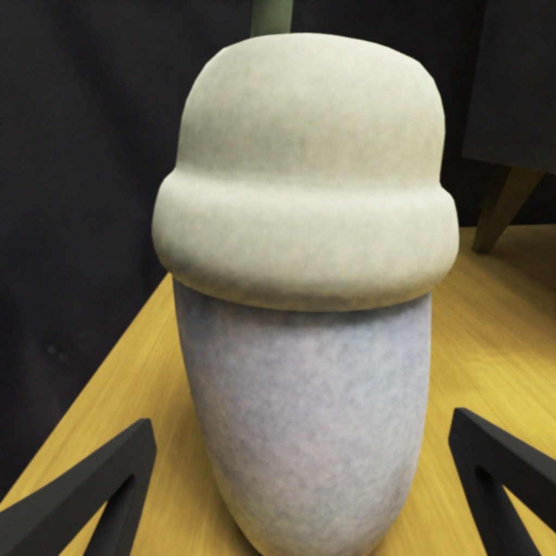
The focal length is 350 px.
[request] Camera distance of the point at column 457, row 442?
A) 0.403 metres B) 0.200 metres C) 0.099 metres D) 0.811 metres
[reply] C
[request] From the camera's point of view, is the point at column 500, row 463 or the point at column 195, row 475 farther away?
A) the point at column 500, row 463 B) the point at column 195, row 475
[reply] B
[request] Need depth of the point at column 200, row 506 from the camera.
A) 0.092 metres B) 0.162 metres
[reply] B
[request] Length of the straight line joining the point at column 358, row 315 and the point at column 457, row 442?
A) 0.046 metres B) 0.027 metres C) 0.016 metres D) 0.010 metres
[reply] A
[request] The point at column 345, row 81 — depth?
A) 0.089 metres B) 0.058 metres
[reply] A
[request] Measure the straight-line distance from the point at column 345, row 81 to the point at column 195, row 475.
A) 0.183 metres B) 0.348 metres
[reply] A
